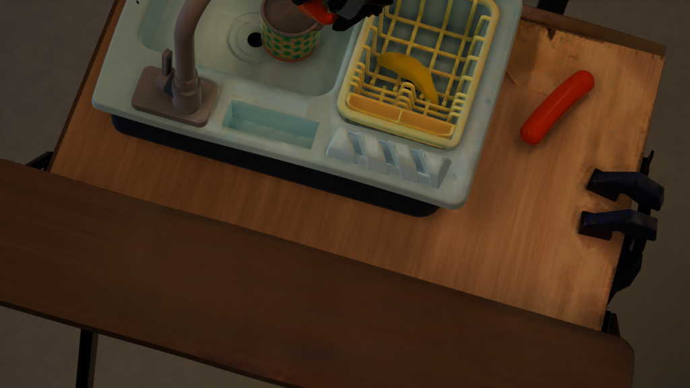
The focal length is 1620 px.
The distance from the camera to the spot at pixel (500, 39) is 1.68 meters.
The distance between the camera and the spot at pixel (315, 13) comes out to 1.60 meters.
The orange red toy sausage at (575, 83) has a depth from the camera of 1.72 meters.
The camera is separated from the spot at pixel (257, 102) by 1.63 meters.
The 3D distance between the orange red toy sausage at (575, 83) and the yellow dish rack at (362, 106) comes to 0.24 meters.
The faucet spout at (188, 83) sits 1.55 meters from the camera.
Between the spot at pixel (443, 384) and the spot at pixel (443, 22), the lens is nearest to the spot at pixel (443, 384).
